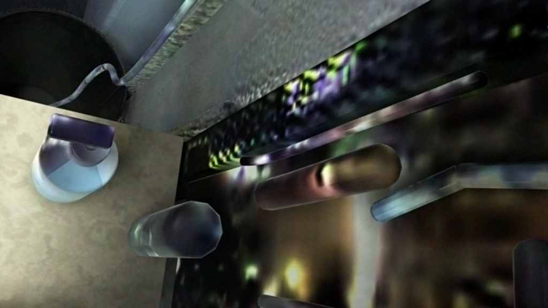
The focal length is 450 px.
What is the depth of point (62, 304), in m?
0.33
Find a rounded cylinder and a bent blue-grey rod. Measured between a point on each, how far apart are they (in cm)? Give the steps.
Rounded cylinder: pixel (348, 170), depth ≈ 17.7 cm
Bent blue-grey rod: pixel (400, 203), depth ≈ 17.6 cm
Gap across the image ≈ 2.4 cm
Depth gap = 17.7 − 17.6 = 0.1 cm
Total distance = √(gap across the image² + depth gap²) = √(2.4² + 0.1²) = 2.4 cm
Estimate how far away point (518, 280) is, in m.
0.12
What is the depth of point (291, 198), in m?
0.22
